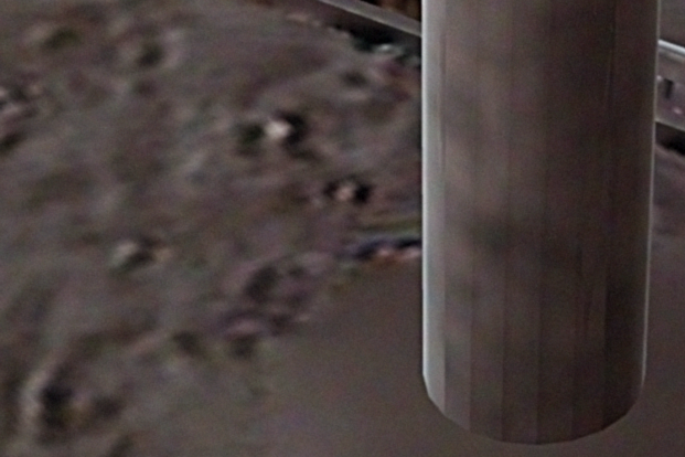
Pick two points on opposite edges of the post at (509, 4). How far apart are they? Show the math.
Real size ≈ 5.4 cm
Opposite edges: (422, 4), (660, 4)
Size in pixels = 660 - 422 = 238 px
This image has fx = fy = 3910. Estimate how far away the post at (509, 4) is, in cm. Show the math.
Distance from the camera = focal length * real size / size in pixels = 3910 * 5.4 / 238 = 88.7 cm
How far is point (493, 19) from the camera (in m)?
0.88
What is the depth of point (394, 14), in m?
1.08
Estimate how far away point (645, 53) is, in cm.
89.5
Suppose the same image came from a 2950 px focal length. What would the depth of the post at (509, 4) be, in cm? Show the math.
Distance from the camera = focal length * real size / size in pixels = 2950 * 5.4 / 238 = 66.9 cm
